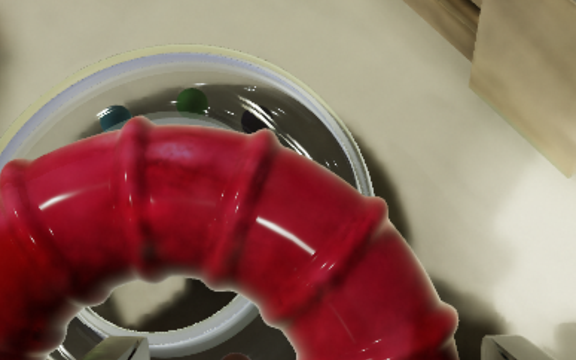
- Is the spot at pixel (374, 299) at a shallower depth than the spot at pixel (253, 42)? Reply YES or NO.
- YES
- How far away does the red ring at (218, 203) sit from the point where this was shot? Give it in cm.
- around 12.0 cm
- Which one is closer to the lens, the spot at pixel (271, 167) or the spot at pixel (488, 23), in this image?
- the spot at pixel (271, 167)
